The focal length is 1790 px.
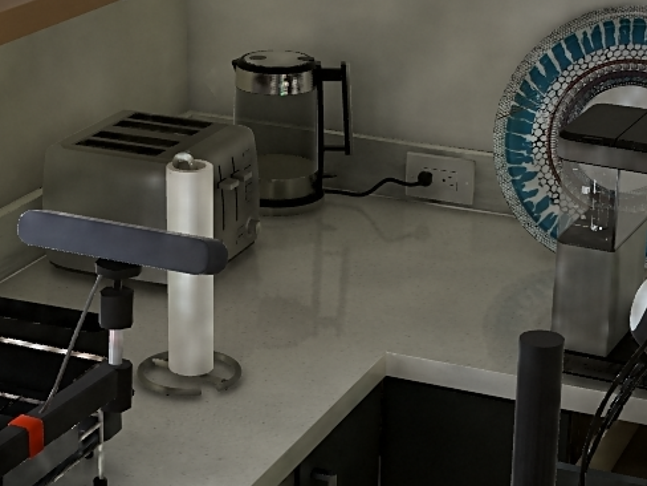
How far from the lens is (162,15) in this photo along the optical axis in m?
3.139

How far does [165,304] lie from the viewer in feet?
8.747

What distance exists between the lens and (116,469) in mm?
2165

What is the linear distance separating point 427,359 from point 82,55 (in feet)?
2.692

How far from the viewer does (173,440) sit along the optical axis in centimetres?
224.2

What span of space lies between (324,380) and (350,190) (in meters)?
0.810

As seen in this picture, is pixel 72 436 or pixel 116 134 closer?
pixel 72 436

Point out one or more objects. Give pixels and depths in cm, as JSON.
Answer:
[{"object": "white paper towel roll", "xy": [198, 319], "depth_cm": 237.3}, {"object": "metal paper towel holder", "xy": [161, 361], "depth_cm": 244.5}]

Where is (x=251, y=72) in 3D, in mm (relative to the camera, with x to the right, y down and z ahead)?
(-120, -283, 2992)

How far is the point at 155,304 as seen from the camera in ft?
8.745

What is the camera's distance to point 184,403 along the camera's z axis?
234.5 cm

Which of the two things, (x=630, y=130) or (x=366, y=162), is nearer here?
(x=630, y=130)

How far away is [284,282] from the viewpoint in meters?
2.761

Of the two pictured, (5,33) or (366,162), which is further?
(366,162)

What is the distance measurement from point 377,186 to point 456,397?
66.6 cm

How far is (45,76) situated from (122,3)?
0.256 m

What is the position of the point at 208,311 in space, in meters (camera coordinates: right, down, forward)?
(-0.152, 0.091, 2.381)

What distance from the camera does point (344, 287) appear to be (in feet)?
9.003
